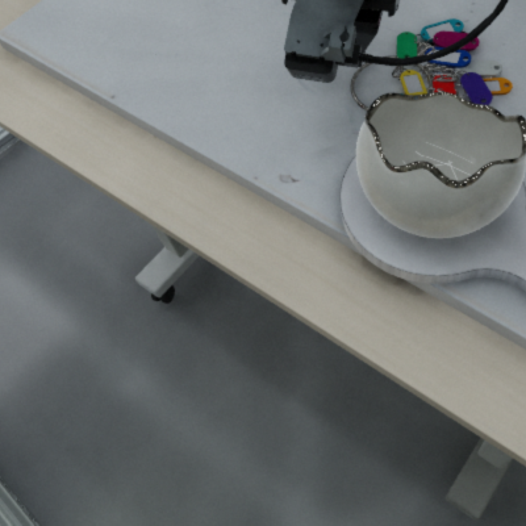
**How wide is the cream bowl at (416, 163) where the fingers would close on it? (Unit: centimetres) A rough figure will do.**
12 centimeters

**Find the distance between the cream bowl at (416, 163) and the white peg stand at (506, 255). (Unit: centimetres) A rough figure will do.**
13 centimeters

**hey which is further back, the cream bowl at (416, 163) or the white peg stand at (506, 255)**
the white peg stand

